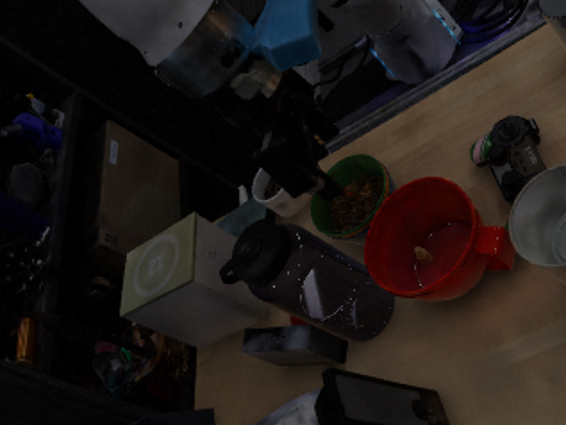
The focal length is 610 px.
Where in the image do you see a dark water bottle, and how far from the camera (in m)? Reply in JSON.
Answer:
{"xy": [336, 291], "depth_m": 0.653}

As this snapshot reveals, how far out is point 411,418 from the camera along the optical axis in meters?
0.57

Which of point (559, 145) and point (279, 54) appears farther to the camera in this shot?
point (559, 145)

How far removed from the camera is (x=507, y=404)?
0.57 m

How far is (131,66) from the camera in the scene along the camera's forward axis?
1763mm

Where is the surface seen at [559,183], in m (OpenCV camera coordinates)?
(0.265, -0.022, 0.541)

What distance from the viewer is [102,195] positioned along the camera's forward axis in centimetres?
145.0

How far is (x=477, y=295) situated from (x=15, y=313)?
0.83m

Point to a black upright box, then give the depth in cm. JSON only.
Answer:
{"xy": [404, 411], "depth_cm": 57.3}

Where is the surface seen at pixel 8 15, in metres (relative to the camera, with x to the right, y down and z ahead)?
(-0.755, -0.517, 1.472)

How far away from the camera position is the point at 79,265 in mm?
1395

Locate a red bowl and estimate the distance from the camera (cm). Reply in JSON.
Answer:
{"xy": [425, 213], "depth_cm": 72.3}

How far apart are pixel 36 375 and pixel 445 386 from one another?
2.369ft

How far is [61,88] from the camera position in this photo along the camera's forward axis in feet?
5.16

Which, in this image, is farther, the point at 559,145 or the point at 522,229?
the point at 559,145

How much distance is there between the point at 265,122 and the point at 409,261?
0.29 metres

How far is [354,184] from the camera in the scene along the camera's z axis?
2.729ft

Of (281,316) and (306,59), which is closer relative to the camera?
(306,59)

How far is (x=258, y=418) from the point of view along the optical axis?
80.2 cm

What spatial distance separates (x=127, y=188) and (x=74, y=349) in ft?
1.63
